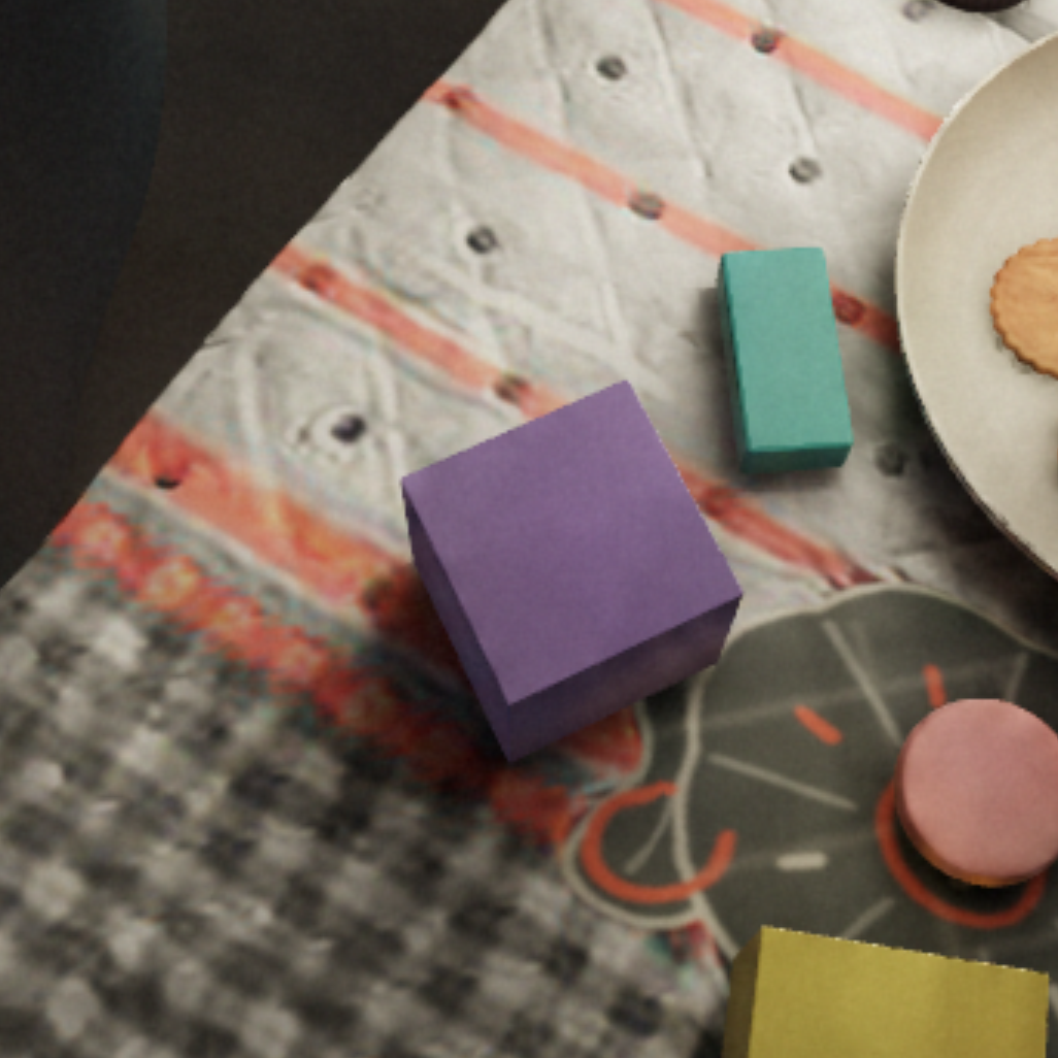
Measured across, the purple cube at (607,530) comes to 6.9 cm.
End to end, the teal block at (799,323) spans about 6.1 cm.
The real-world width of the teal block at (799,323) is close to 3.0 cm.
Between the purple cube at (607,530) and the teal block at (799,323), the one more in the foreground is the purple cube.
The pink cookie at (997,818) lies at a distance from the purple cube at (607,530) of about 12.3 cm.
